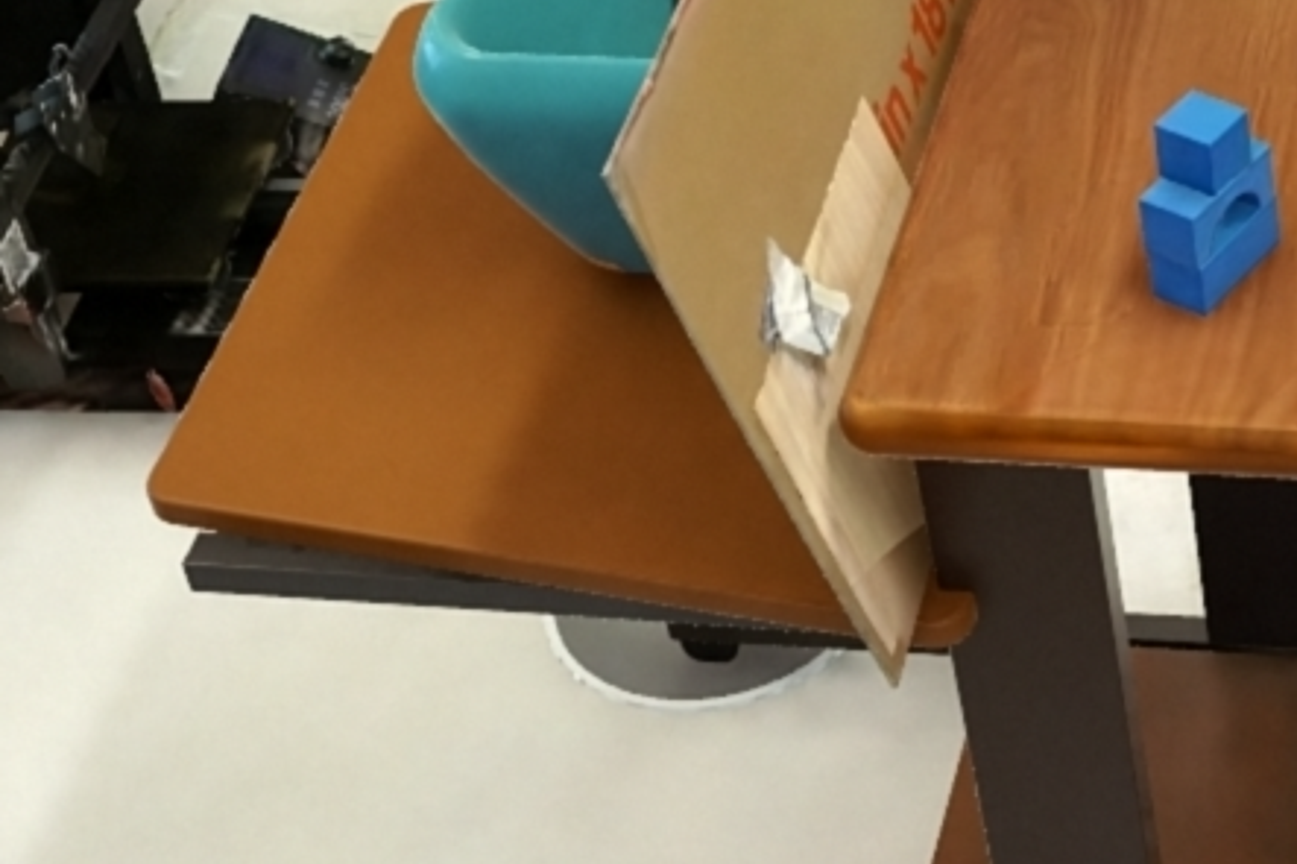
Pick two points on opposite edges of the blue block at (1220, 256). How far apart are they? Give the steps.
True size ≈ 6.6 cm
Edge pixels: (1156, 296), (1279, 220)
Size in the image = √((1279 − 1156)² + (296 − 220)²) = 145 px
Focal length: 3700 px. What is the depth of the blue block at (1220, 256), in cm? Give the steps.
Depth = focal length × true size / size in the image = 3700 × 6.6 / 145 = 168.4 cm
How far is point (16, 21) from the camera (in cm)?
301.0
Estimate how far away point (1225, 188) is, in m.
1.603
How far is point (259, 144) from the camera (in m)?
2.934
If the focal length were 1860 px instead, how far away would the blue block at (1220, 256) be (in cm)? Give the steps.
Depth = focal length × true size / size in the image = 1860 × 6.6 / 145 = 84.7 cm
